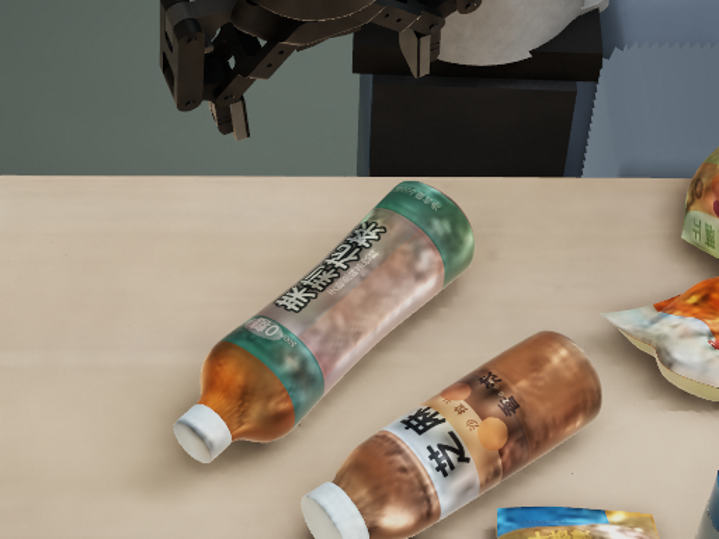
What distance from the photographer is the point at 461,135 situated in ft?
4.164

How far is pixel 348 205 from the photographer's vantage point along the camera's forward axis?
1157 millimetres

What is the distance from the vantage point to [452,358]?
1.078 metres

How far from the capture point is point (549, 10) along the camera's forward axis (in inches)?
47.80

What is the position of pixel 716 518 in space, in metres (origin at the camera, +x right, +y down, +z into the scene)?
(0.179, 0.125, 0.899)

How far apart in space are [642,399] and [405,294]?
0.154 m

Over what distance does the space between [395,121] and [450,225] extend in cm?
20.9

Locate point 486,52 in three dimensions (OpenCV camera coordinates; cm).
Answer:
(8.6, -14.6, 121.1)

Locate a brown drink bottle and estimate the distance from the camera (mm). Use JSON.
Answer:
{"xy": [393, 462], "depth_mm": 958}

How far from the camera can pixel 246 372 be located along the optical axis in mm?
991

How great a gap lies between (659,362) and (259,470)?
24.4 cm

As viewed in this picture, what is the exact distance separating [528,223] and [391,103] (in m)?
0.156

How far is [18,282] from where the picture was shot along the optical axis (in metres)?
1.108

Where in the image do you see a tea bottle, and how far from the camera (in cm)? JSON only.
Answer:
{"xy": [245, 386], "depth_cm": 99.0}

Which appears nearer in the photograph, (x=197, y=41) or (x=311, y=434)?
(x=197, y=41)

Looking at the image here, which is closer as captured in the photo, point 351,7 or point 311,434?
point 351,7

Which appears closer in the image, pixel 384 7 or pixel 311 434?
pixel 384 7

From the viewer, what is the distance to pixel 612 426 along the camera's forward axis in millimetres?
1049

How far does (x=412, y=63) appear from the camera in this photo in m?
0.861
